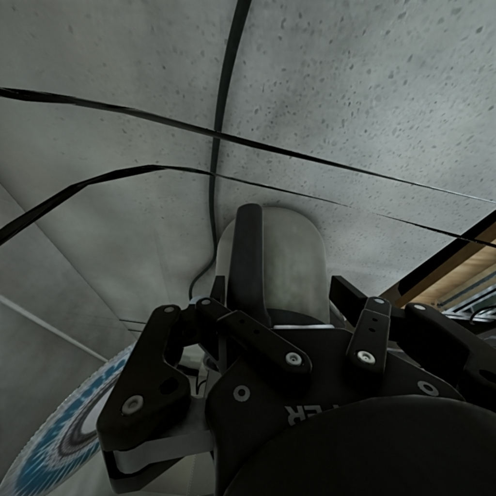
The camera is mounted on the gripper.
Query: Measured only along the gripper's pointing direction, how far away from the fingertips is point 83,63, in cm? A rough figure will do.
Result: 5 cm
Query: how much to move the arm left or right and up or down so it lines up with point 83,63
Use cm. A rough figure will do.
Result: left: 16 cm; up: 18 cm
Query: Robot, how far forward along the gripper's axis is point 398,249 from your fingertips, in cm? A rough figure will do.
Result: 12 cm
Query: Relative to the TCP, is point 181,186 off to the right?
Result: no
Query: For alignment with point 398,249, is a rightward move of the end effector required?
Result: yes
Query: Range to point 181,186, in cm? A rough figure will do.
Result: 24 cm
